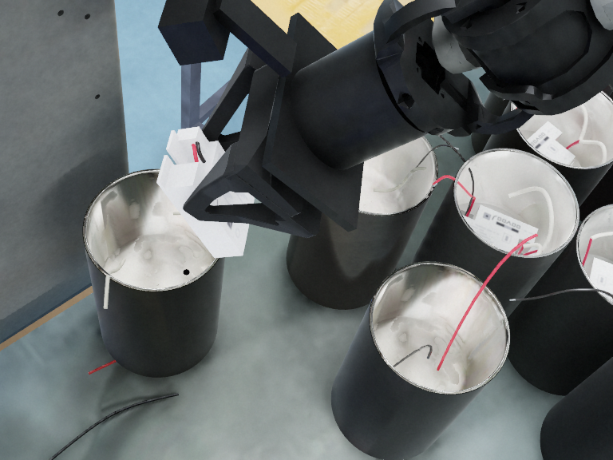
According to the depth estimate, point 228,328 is 0.690 metres from the camera.
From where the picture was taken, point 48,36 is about 0.496 metres away.
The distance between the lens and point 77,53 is 0.525 metres.
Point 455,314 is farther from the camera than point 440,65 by 0.206 metres.
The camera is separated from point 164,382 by 0.659 metres.
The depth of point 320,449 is 0.649 metres.
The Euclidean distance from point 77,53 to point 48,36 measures 0.031 metres.
